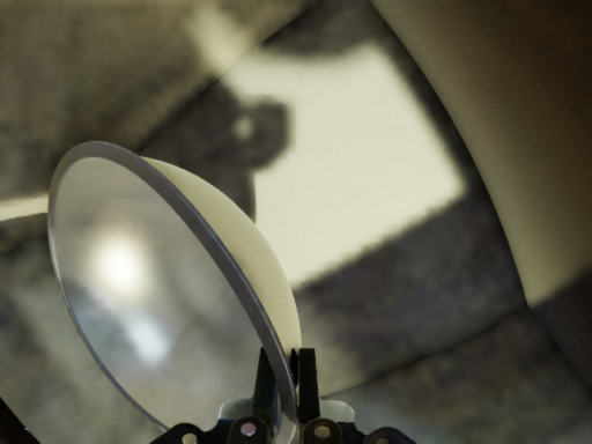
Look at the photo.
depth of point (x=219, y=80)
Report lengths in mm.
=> 207 mm.
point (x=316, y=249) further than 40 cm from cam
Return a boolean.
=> False
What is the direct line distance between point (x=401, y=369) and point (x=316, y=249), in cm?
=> 14.4 cm.
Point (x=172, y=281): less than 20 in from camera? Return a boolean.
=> True
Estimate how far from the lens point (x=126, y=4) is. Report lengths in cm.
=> 8.3 cm.
